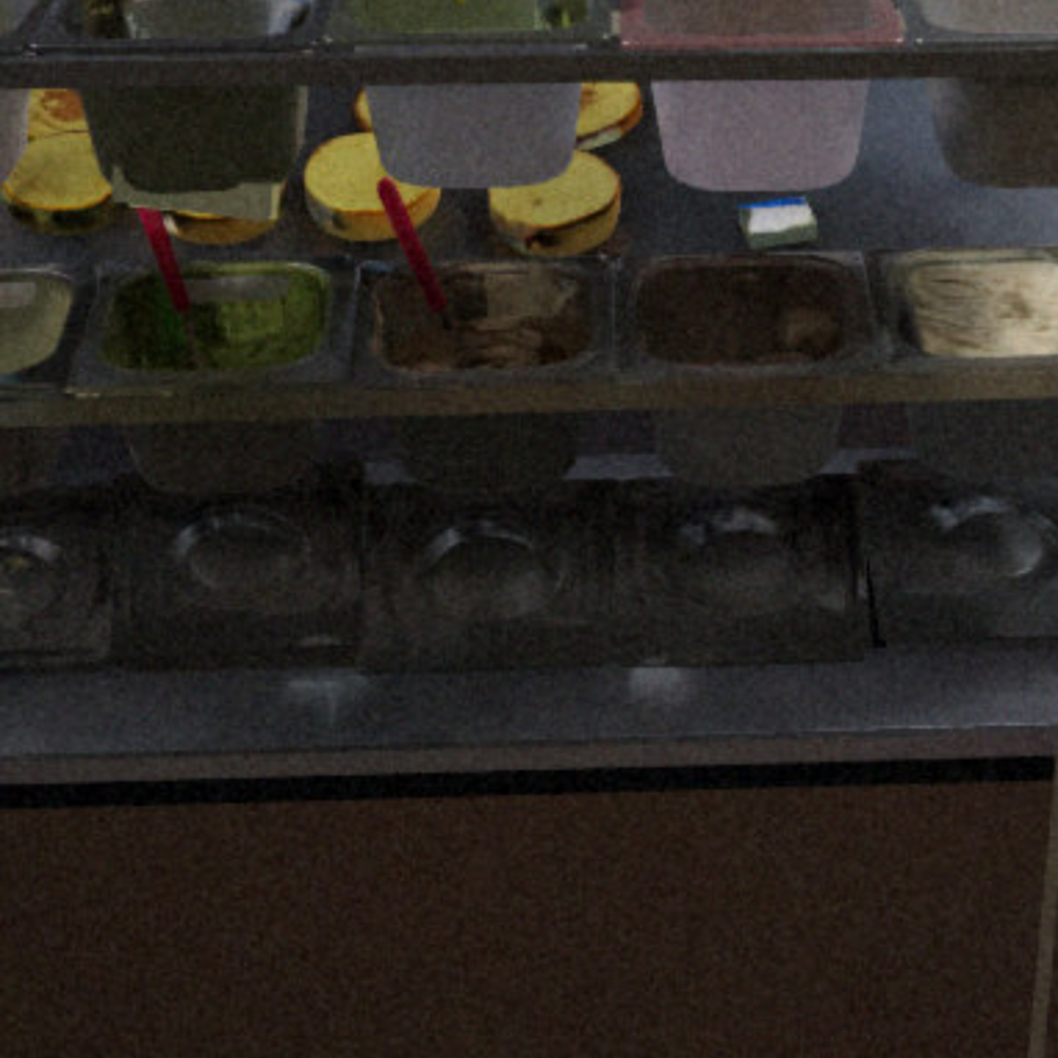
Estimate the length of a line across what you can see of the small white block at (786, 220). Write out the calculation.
Physical span ≈ 5.2 cm
Edges: (742, 228), (814, 216)
Span in pixels = √((814 - 742)² + (228 - 216)²) = 73 px
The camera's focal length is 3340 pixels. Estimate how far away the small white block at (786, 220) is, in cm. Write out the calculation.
Depth = focal length × physical span / span in pixels = 3340 × 5.2 / 73 = 237.9 cm
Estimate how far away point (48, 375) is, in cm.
200.4
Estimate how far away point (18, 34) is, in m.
1.87
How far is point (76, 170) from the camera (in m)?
2.35
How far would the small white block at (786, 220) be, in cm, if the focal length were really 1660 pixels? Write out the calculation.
Depth = focal length × physical span / span in pixels = 1660 × 5.2 / 73 = 118.2 cm
